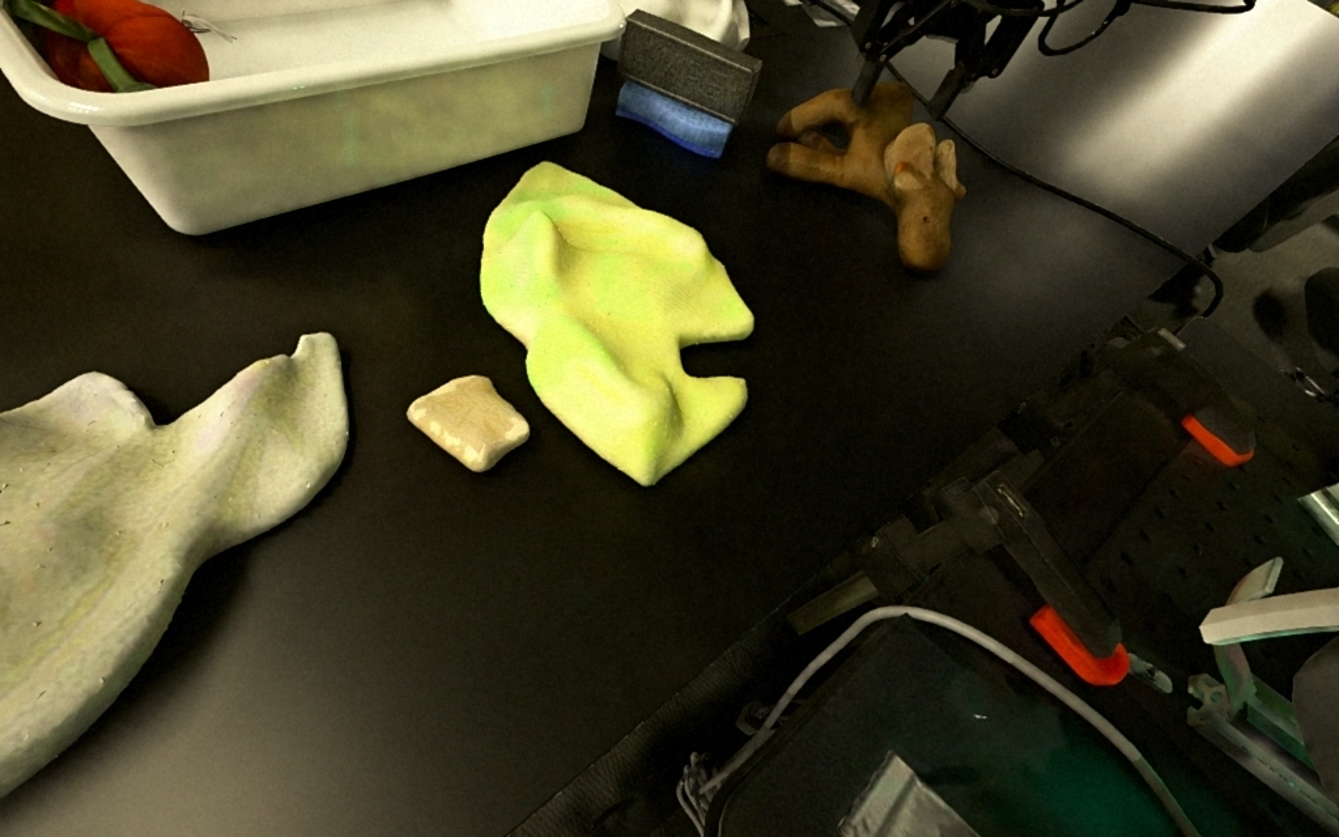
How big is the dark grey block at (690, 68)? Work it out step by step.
Actual span ≈ 12.9 cm
Edge pixels: (621, 38), (752, 95)
Apparent span = √((752 − 621)² + (95 − 38)²) = 143 px
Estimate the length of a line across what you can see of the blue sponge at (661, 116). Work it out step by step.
Actual span ≈ 10.9 cm
Edge pixels: (618, 98), (725, 144)
Apparent span = √((725 − 618)² + (144 − 98)²) = 116 px
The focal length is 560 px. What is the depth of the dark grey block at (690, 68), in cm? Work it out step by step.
Distance from the camera = focal length × actual span ÷ apparent span = 560 × 12.9 ÷ 143 = 50.5 cm
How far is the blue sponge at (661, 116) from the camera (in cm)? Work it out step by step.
Distance from the camera = focal length × actual span ÷ apparent span = 560 × 10.9 ÷ 116 = 52.6 cm
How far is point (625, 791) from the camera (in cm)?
86.4
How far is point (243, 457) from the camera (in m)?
0.263
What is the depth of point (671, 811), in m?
0.790
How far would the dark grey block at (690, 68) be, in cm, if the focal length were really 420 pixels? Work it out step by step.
Distance from the camera = focal length × actual span ÷ apparent span = 420 × 12.9 ÷ 143 = 37.9 cm
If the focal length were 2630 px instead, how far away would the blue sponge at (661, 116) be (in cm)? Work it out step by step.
Distance from the camera = focal length × actual span ÷ apparent span = 2630 × 10.9 ÷ 116 = 247.1 cm
